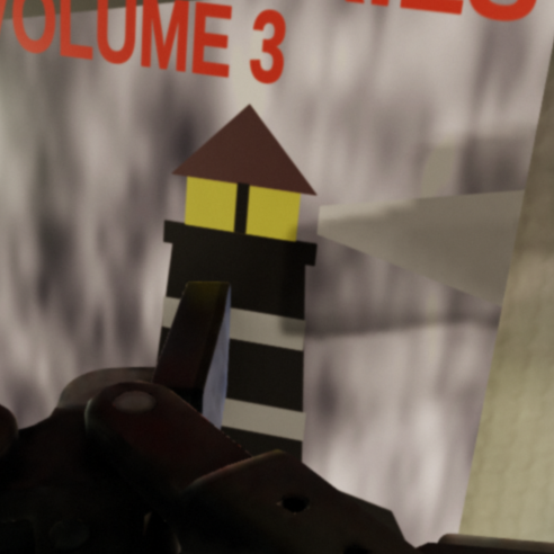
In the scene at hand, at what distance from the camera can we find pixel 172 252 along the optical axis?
6.70 inches

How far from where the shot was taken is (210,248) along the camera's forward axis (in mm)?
168

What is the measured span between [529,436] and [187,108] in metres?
0.109

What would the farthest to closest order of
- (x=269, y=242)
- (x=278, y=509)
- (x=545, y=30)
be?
(x=269, y=242), (x=545, y=30), (x=278, y=509)

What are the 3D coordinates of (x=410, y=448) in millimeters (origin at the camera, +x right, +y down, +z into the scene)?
(25, 32, 174)

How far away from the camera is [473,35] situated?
0.145 metres

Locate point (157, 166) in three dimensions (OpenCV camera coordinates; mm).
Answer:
(-21, -20, 165)

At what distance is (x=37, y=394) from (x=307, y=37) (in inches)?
3.54

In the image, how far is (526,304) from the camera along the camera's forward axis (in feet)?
0.649

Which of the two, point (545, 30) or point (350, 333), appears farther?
point (350, 333)

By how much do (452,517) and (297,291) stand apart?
0.175 ft

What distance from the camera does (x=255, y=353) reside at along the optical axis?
0.571 ft

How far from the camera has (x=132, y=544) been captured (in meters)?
0.112

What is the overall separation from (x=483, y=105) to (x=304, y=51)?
30 mm

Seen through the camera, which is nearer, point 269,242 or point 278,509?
point 278,509

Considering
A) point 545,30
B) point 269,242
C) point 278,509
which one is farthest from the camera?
point 269,242

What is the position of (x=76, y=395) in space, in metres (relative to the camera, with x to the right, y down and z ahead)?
(-0.026, 0.015, 0.122)

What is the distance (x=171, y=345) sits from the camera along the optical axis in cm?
13.1

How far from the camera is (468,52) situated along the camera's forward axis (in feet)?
0.480

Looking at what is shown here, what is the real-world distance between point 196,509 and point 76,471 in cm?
2.3

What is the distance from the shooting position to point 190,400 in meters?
0.119
